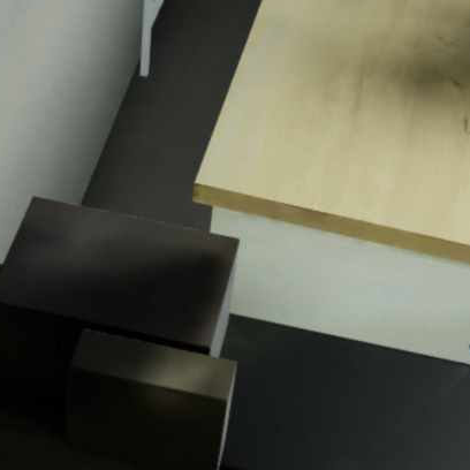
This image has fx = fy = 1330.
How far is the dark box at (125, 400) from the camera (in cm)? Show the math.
Physical span ≈ 9.4 cm
Edge pixels: (68, 388), (227, 422)
Apparent span = √((227 - 68)² + (422 - 388)²) = 163 px
Distance from the camera = focal length × physical span / apparent span = 1330 × 9.4 / 163 = 76.7 cm
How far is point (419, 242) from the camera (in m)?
1.314
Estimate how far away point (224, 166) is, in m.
1.351
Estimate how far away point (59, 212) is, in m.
0.841
